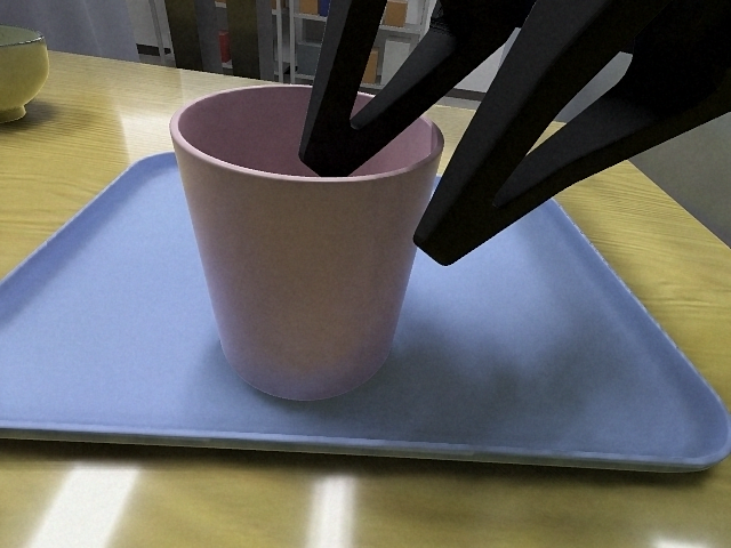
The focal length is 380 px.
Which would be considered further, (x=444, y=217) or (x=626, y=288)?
(x=626, y=288)

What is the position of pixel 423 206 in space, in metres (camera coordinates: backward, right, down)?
(-0.114, 0.017, -0.020)

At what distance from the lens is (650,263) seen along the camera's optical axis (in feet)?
0.873

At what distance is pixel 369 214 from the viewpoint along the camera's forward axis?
0.319ft

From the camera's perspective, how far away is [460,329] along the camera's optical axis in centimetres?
19.1

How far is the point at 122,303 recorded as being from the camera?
0.181 metres

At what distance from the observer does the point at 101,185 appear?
0.270m

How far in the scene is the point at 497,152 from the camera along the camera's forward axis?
61 millimetres

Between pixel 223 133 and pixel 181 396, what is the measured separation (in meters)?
0.100

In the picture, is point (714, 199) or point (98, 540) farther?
point (714, 199)

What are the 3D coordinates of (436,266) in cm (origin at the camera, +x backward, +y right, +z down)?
(-23.0, 4.3, -0.4)

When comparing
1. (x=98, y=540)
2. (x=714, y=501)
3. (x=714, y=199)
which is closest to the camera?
(x=98, y=540)

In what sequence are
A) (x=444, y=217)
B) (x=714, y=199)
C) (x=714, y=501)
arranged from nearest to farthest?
(x=444, y=217)
(x=714, y=501)
(x=714, y=199)

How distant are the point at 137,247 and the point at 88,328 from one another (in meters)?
0.061

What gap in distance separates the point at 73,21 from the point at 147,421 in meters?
1.112

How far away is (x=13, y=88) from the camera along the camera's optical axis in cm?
31.1

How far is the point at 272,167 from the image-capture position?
160 millimetres

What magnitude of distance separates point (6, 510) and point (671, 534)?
214mm

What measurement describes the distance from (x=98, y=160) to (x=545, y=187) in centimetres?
33.6

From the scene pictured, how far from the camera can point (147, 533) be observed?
0.381 feet

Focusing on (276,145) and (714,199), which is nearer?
(276,145)

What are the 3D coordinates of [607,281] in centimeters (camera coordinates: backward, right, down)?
(-22.4, 14.1, 0.4)

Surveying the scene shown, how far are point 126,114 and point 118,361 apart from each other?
324 millimetres
